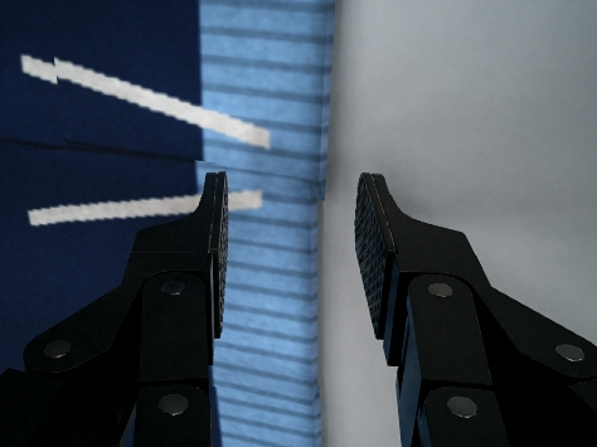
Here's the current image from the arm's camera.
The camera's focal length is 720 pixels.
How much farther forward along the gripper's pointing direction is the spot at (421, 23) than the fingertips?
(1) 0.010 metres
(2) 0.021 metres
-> (1)
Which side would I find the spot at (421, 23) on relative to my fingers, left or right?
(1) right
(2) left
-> (1)
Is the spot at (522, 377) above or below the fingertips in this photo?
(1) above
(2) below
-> (2)
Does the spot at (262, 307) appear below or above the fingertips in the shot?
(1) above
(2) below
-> (2)
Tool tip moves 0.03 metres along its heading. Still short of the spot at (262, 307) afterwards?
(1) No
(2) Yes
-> (1)
